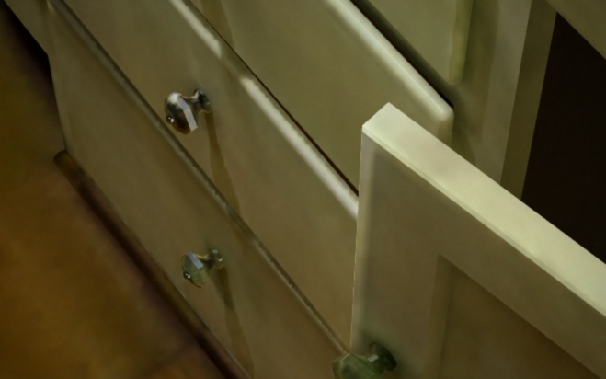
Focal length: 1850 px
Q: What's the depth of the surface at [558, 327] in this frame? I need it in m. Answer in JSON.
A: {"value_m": 0.76}
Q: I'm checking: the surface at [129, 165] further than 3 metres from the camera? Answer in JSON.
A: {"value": false}
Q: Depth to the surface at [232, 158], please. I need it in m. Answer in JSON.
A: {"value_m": 1.25}
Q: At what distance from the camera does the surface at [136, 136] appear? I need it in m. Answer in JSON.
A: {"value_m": 1.43}
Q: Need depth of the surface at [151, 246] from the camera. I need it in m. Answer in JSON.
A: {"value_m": 1.56}
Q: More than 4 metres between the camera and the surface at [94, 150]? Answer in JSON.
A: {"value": false}
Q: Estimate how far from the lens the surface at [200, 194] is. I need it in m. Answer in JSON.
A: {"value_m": 1.36}
